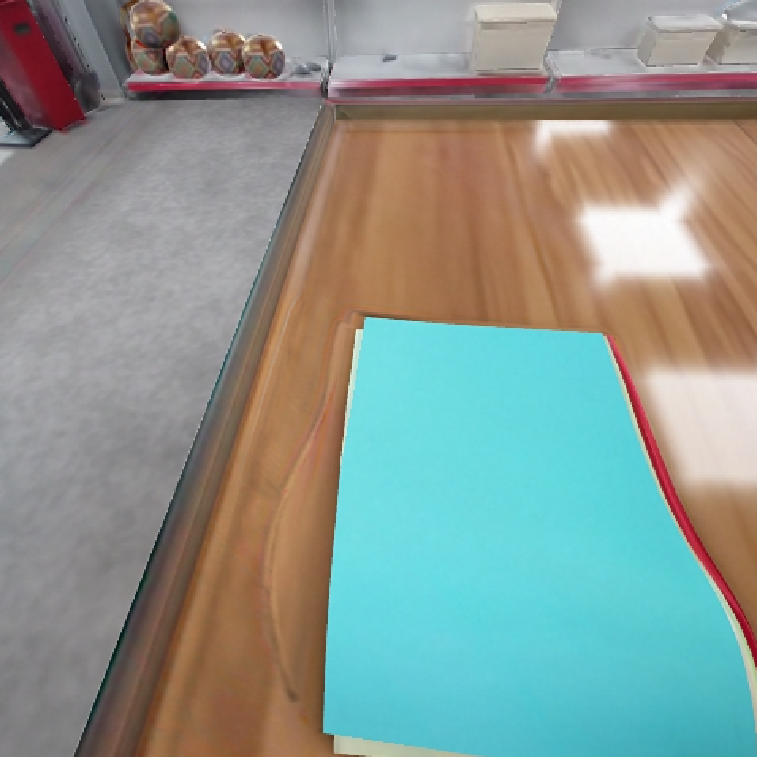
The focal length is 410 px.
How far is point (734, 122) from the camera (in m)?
0.595
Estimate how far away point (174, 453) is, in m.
1.055
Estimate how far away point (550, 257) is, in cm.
43.8
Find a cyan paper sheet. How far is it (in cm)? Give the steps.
Position in the image: (543, 550)
Edges: (334, 531), (693, 556)
Apparent span = √((693 - 334)² + (556 - 531)²) = 360 px
Real span ≈ 21.6 cm
Depth = focal length · real span / apparent span = 410 · 21.6 / 360 = 24.6 cm
